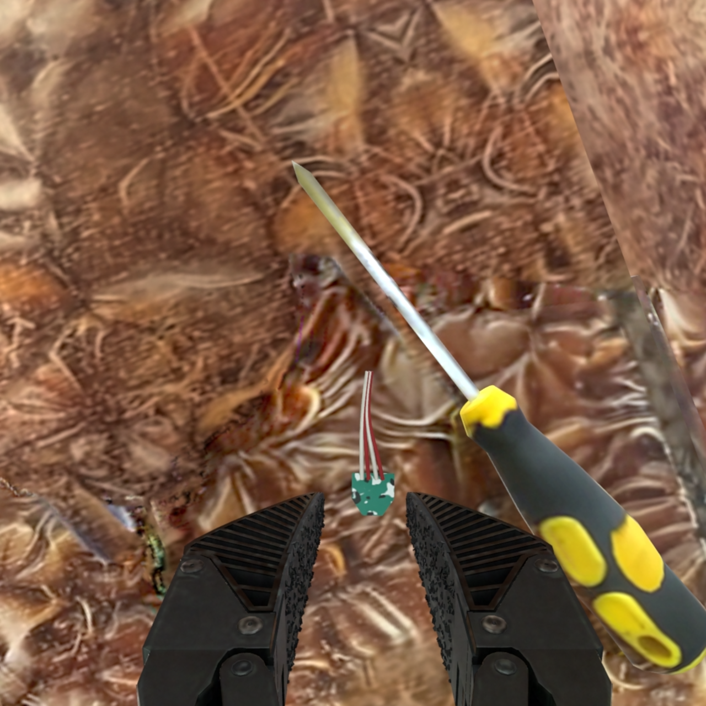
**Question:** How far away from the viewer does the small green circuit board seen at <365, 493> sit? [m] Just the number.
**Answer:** 0.221

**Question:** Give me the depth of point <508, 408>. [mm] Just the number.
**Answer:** 204

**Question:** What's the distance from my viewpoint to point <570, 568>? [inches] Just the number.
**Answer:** 7.9

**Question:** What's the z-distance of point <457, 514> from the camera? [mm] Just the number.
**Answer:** 168

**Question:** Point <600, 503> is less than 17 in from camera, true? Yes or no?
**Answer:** yes

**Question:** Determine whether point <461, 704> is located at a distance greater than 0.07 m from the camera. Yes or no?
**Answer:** yes

